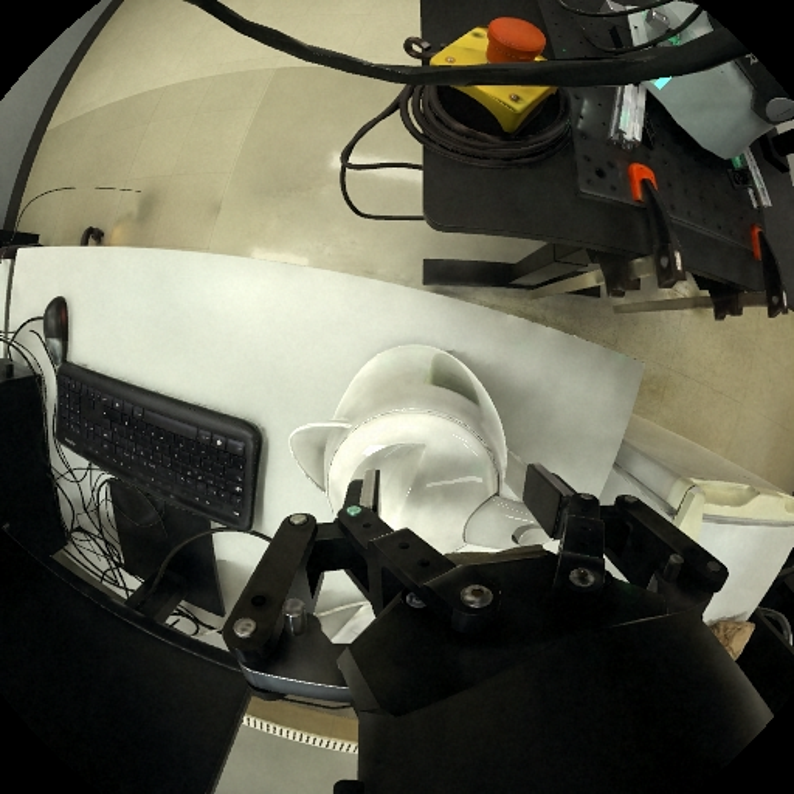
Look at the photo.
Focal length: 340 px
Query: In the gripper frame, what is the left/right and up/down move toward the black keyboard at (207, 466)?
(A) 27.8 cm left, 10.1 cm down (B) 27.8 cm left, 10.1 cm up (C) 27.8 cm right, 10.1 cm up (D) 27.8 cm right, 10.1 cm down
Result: A
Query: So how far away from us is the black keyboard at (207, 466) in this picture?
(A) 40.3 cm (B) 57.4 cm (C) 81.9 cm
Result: A
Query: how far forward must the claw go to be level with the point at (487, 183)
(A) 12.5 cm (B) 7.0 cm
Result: A
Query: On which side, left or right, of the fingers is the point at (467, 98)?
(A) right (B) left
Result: A
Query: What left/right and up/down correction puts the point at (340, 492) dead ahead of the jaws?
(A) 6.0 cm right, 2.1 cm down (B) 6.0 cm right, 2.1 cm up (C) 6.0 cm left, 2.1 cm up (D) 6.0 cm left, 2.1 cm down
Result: D
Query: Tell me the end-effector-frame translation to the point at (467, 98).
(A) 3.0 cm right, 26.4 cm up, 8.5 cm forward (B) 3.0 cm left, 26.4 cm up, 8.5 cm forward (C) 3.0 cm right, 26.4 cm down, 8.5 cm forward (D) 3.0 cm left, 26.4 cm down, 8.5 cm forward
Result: A
